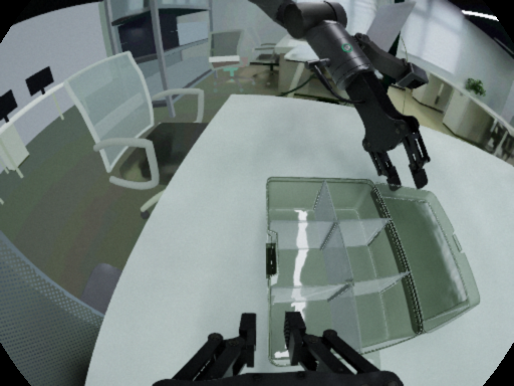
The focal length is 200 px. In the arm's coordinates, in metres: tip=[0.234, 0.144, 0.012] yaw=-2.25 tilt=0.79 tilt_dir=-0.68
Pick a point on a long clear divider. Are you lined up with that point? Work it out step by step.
Long clear divider: at (364, 285)
Where the gripper would land if lowered straight down: (269, 319)
Gap right in the image ≈ 0.075 m
Gap up in the image ≈ 0.019 m
Image right, in the arm's axes = (cos(yaw), sin(yaw)) = (cos(-2.25), sin(-2.25)) = (-0.628, -0.778)
Image up, in the arm's axes = (-sin(yaw), cos(yaw)) = (0.778, -0.628)
Move = gap right × image right + gap up × image up = 0.075 × (-0.628, -0.778) + 0.019 × (0.778, -0.628) = (-0.032, -0.070) m
Target = tip + move = (0.234, 0.144) + (-0.032, -0.070) = (0.202, 0.074) m
Distance to move = √((-0.032)² + (-0.070)²) = 0.077 m
Lined up (within 0.02 m)? 0.077 ≥ 0.02, so no
